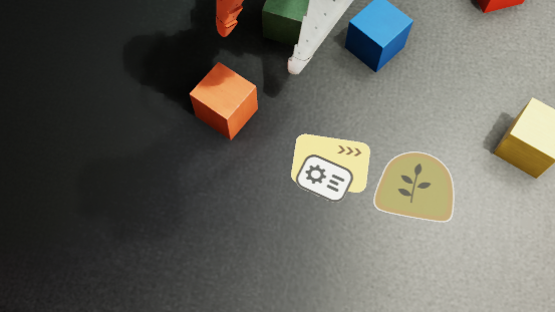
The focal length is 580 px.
Q: Along the viewing direction, how far away is the yellow cube at (539, 139) in inches? Roughly is fine. Tell me briefly.
A: Looks like 13 inches.
Q: Is the orange cube at (216, 101) more than 3 inches in width? Yes or no?
A: No
Q: Report the depth value at the orange cube at (216, 101). In inches, please. Roughly is fine. Tell me briefly.
A: About 14 inches.
Q: How much distance separates the camera from the blue cube at (374, 42) in inches? Roughly is fine. Answer in a sentence.
A: The camera is 14 inches from the blue cube at (374, 42).
